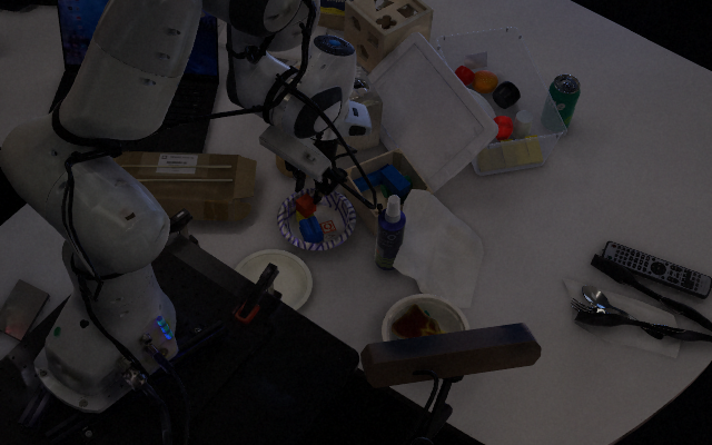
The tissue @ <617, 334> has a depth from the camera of 160 cm.
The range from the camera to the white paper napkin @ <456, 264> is 168 cm.
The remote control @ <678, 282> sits 165 cm from the camera.
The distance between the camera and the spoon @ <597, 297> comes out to 165 cm.
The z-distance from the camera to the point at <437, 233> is 170 cm.
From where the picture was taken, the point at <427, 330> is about 154 cm away.
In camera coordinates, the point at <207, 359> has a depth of 138 cm.
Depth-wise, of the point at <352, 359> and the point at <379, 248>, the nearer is the point at <352, 359>.
